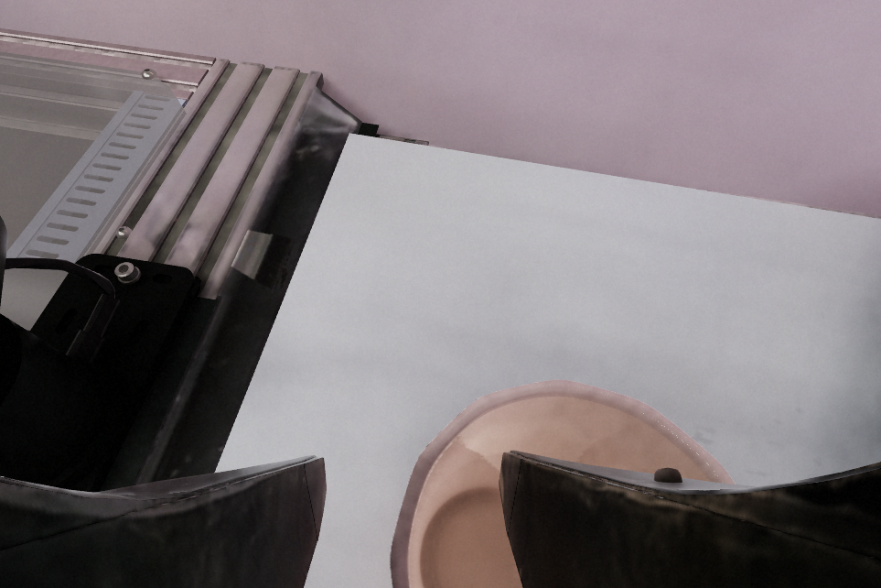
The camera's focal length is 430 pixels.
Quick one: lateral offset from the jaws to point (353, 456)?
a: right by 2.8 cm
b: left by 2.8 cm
b: left by 2.8 cm
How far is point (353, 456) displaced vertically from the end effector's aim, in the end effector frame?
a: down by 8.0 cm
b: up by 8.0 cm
a: down by 8.0 cm
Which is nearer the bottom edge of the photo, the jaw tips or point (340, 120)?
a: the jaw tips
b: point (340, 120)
a: the jaw tips
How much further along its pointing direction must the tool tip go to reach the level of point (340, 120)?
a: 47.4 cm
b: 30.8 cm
b: 30.8 cm
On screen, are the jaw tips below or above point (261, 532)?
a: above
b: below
a: above
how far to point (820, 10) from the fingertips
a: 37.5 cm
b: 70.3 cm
a: 37.5 cm
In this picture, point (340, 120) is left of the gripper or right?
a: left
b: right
a: left
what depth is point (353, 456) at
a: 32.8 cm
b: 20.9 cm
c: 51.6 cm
b: 20.9 cm
